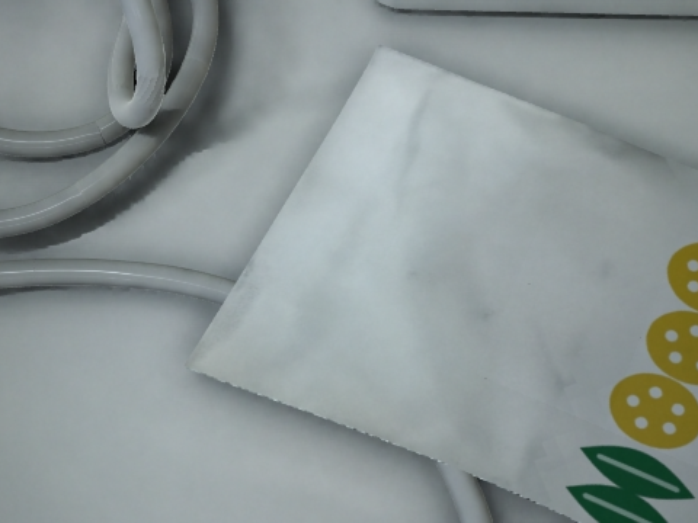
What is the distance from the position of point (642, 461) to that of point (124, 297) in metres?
0.161

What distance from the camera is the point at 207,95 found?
0.461 metres

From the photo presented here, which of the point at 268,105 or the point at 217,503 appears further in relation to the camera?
the point at 268,105

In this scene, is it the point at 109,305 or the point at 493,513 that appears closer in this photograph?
the point at 493,513

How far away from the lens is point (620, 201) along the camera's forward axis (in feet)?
1.362

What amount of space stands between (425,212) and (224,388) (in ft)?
0.258

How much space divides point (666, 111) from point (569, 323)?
0.268ft

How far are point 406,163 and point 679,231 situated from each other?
0.083 metres

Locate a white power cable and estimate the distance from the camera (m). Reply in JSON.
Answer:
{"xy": [143, 48], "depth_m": 0.388}

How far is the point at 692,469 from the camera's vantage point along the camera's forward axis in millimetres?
386

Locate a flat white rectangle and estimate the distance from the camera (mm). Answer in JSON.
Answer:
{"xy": [547, 339], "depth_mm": 401}

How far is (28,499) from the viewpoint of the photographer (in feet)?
1.341

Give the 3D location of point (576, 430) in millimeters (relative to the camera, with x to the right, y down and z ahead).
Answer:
(63, 47, 392)

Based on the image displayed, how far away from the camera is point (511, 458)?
0.388m

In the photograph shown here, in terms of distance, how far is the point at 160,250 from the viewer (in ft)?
1.438

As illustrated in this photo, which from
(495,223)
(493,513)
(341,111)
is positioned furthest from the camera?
(341,111)

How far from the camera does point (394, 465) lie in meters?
0.400

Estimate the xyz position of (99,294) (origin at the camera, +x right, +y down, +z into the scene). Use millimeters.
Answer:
(-76, 10, 434)

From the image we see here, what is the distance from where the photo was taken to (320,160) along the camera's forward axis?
43.7cm
